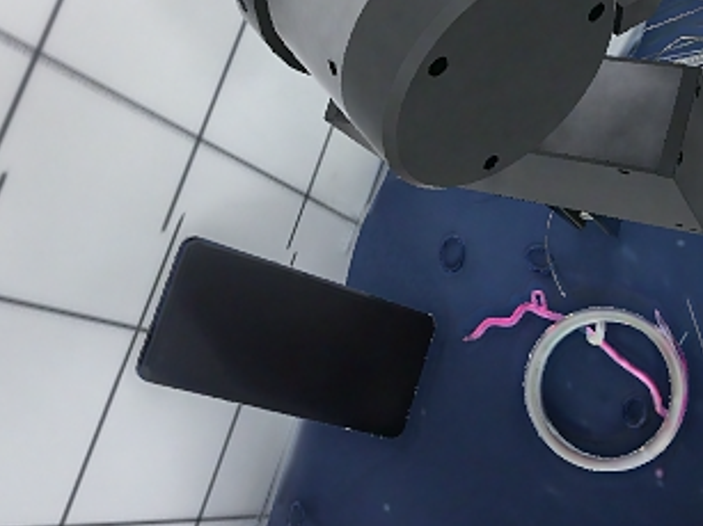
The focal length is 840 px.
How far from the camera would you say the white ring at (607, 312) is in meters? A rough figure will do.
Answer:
0.46 m
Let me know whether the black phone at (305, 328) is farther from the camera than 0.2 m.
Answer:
yes
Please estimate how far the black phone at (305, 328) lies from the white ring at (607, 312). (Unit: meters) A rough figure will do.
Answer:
0.17 m
